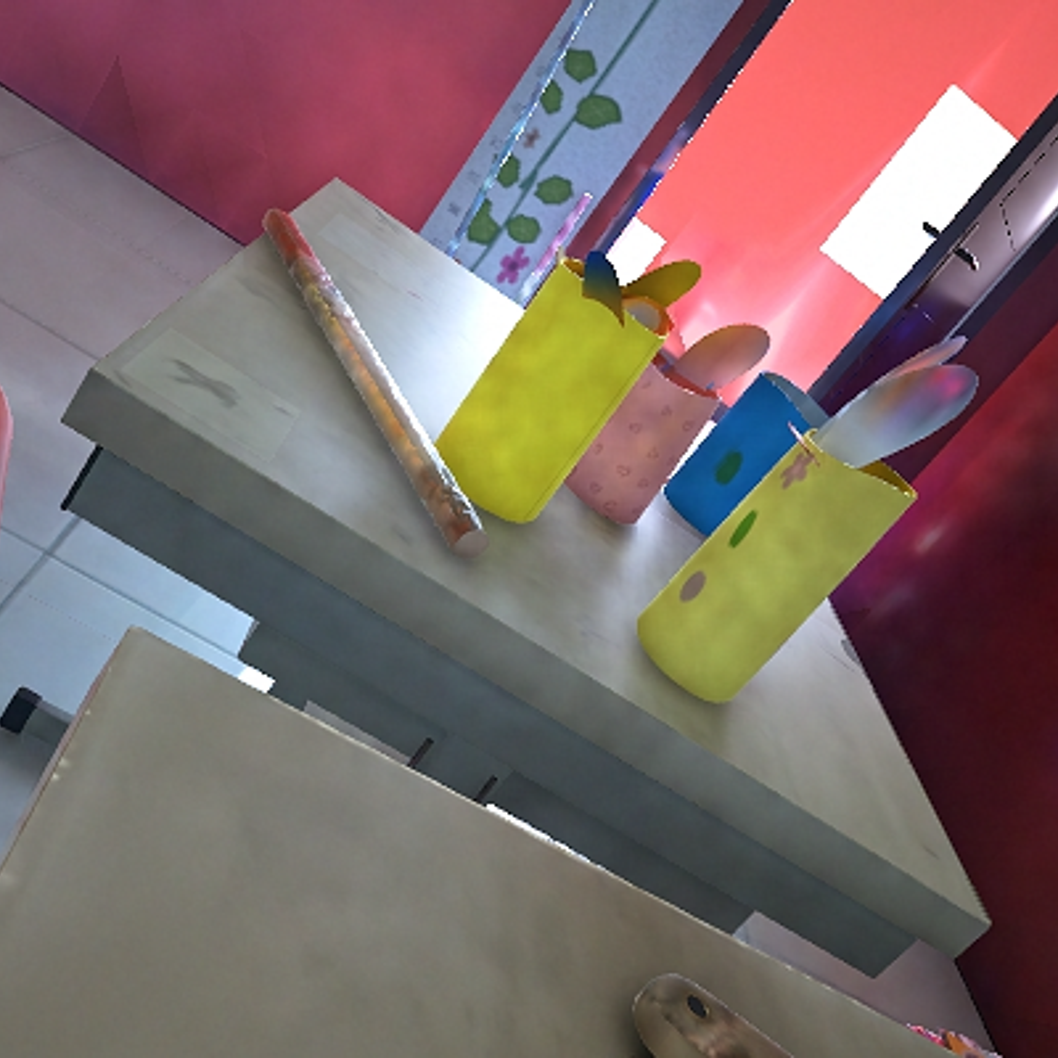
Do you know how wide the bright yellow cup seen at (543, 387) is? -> 6.6 centimeters.
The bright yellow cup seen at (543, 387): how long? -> 13.3 centimeters.
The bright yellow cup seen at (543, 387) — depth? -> 55.4 centimeters.
